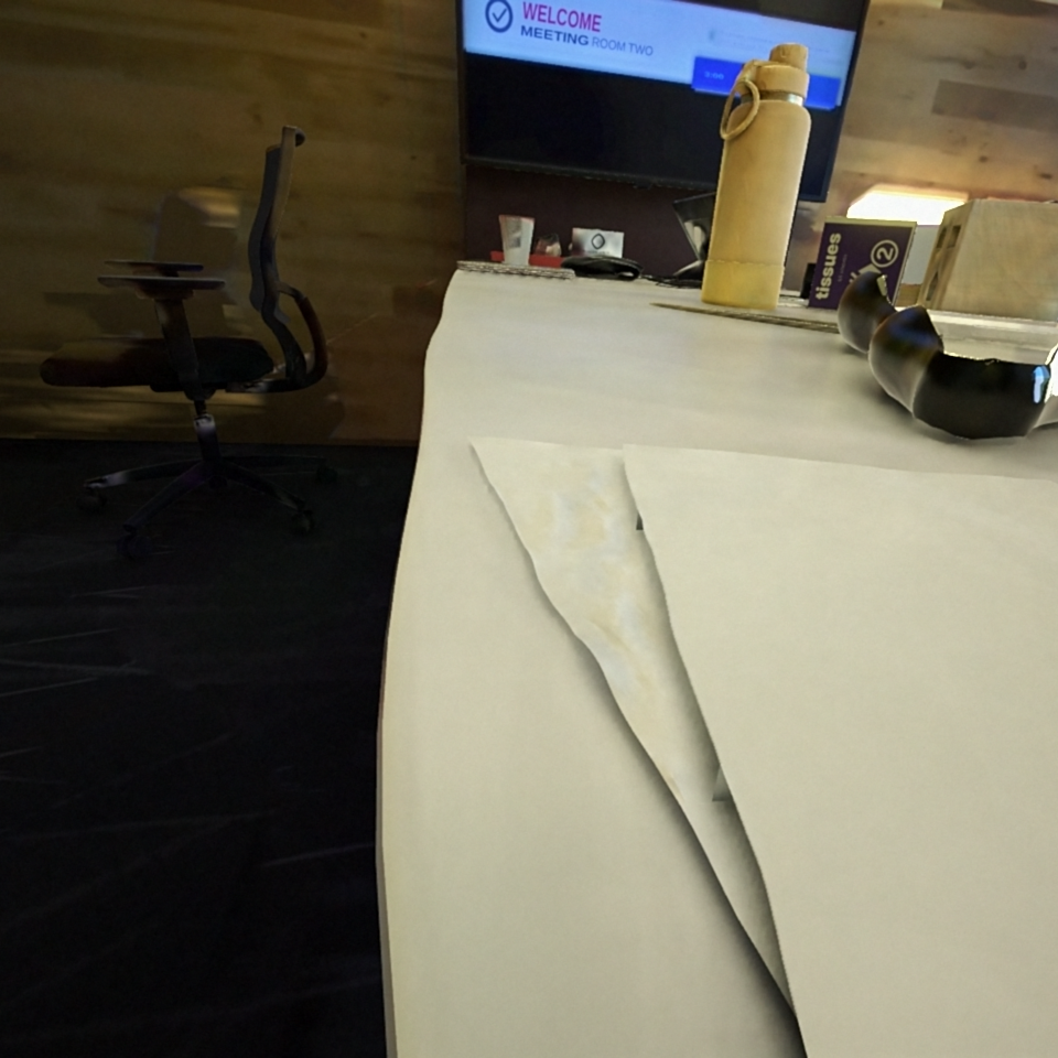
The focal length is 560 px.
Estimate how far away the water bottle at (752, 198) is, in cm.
63.9
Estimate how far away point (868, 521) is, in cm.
7.8
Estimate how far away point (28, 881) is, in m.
0.735
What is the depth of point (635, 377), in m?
0.196
